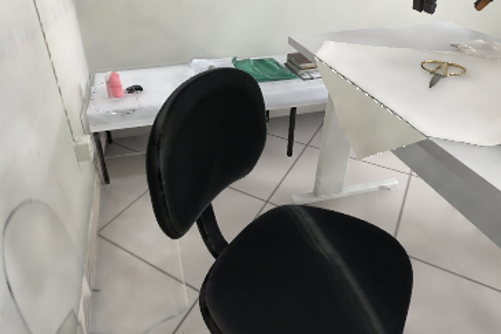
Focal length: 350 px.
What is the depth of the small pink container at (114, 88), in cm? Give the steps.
Real size ≈ 11.7 cm
Endpoints: (111, 71), (117, 98)
Size in the image = √((117 - 111)² + (98 - 71)²) = 28 px
Depth = focal length · real size / size in the image = 350 · 11.7 / 28 = 146.2 cm
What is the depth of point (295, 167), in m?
1.755
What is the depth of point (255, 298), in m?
0.654
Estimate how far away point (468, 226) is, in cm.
140.0
